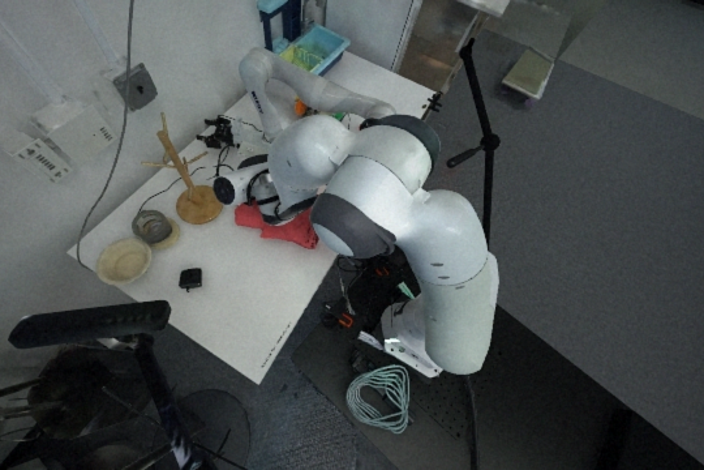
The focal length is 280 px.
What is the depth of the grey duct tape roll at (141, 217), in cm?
89.4
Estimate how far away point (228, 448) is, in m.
1.283
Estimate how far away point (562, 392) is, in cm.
85.8
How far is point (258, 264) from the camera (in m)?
0.953
